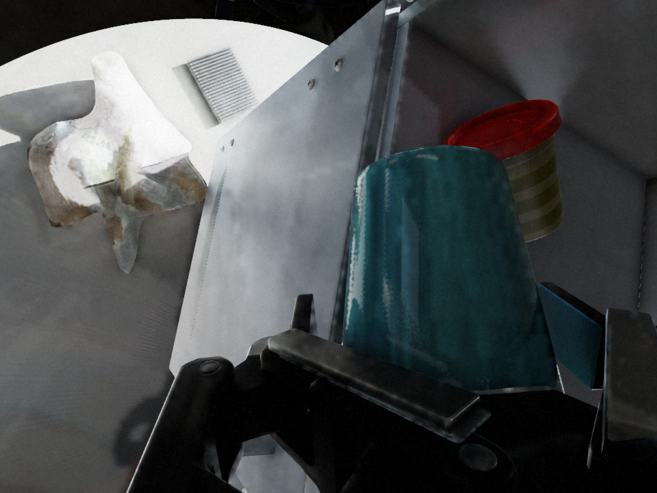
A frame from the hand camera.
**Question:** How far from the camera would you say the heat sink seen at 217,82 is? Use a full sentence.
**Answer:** The distance between the lens and the heat sink seen at 217,82 is 0.487 m.

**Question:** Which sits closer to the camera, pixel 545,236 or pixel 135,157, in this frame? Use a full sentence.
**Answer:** Of pixel 135,157 and pixel 545,236, the one nearer the lens is pixel 545,236.

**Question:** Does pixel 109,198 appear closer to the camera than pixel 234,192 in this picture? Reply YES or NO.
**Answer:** NO

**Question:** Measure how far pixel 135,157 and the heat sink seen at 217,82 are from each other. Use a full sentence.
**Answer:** The distance separating pixel 135,157 and the heat sink seen at 217,82 is roughly 0.161 m.

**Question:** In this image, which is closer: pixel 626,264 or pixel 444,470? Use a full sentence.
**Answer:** Of pixel 444,470 and pixel 626,264, the one nearer the lens is pixel 444,470.

